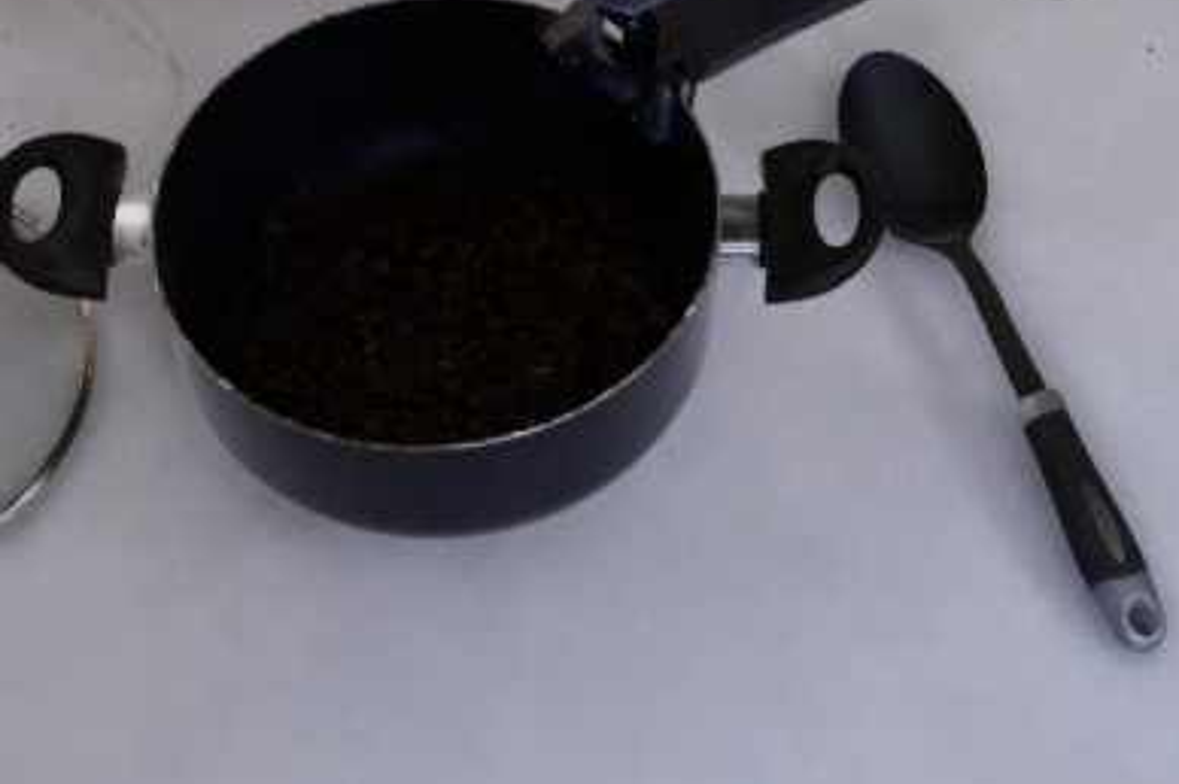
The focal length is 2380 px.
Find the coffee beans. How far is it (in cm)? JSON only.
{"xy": [463, 180], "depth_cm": 114.6}
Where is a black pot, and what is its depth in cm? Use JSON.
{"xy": [411, 74], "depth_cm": 112.8}
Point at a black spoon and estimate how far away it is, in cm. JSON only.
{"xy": [937, 129], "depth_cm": 122.6}
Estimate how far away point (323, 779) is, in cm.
99.9
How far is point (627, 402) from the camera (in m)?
0.982
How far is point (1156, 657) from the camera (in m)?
1.069
